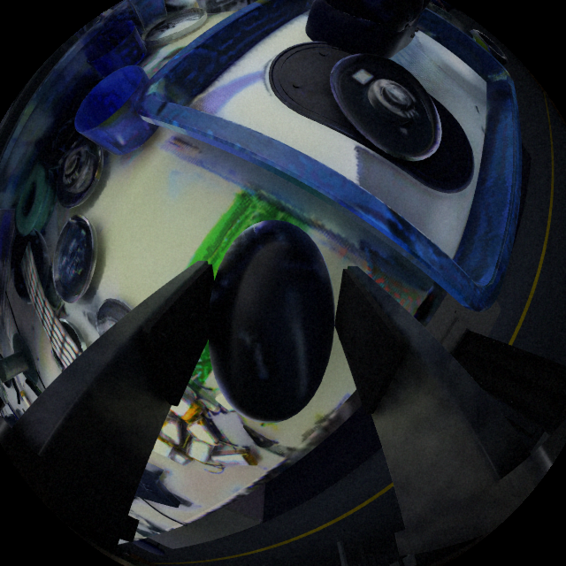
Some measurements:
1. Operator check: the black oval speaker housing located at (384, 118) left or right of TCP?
Right.
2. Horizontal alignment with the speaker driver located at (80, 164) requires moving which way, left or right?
Left.
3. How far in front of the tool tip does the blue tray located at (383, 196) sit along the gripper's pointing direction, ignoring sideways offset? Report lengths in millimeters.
60 mm.
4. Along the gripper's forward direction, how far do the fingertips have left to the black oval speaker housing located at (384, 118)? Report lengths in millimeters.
69 mm.
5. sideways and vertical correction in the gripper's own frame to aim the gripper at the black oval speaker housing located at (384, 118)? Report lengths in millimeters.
69 mm to the right and 96 mm up.
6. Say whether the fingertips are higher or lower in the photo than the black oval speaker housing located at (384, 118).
Lower.
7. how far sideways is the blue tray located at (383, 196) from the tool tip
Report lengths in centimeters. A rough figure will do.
6 cm to the right.
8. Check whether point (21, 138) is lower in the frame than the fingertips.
No.
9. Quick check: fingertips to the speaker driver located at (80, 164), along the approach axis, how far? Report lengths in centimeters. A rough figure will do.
7 cm.
